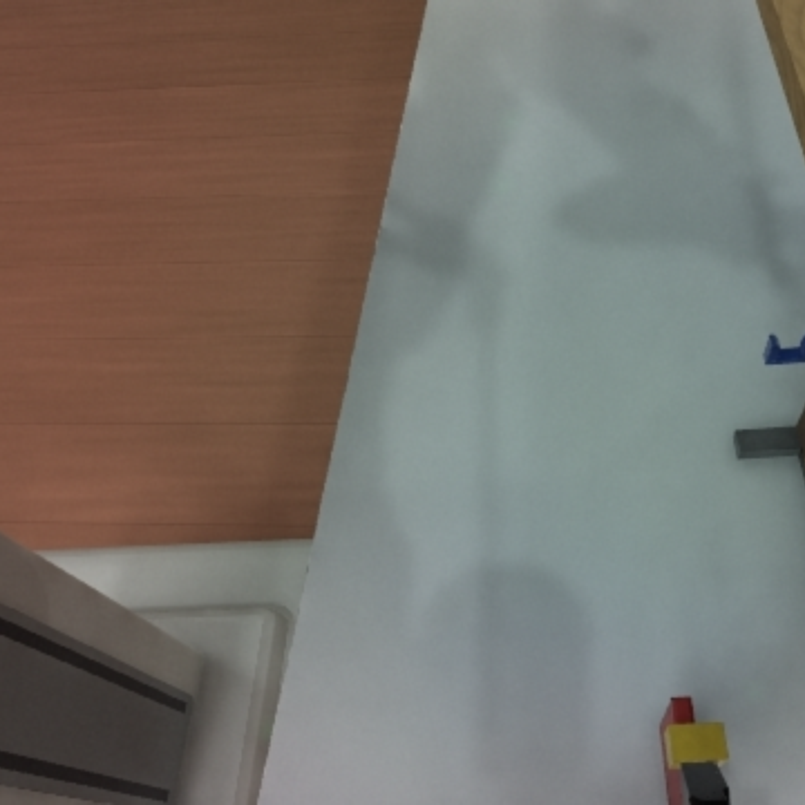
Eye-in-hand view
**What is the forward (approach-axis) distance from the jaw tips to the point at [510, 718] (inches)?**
7.5 inches

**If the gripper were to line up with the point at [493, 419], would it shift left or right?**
left

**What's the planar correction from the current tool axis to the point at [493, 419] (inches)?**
3.6 inches to the left, then 3.6 inches up

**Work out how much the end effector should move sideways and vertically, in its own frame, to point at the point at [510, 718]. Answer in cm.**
7.6 centimeters to the left, then 5.2 centimeters down

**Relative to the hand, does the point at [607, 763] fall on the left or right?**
left

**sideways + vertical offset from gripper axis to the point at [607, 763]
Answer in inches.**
1.2 inches to the left, then 2.7 inches down

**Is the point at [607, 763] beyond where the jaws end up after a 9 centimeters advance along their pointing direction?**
yes

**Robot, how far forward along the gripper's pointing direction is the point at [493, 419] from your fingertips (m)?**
0.272 meters

